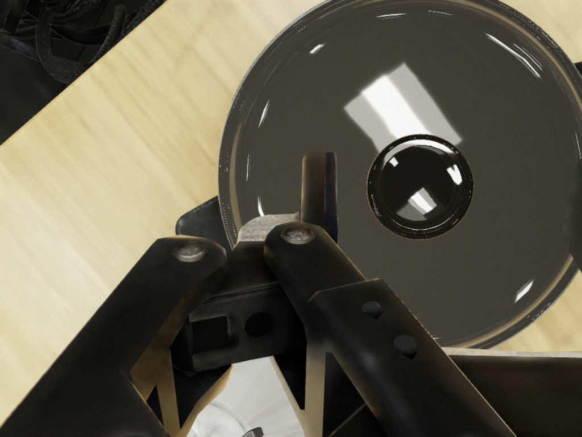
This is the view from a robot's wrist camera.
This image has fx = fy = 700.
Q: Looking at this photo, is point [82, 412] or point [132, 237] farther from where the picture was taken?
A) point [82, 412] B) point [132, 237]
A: B
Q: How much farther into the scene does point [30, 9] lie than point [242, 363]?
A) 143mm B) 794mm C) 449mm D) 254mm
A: D
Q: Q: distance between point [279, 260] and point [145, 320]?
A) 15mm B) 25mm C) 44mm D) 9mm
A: B
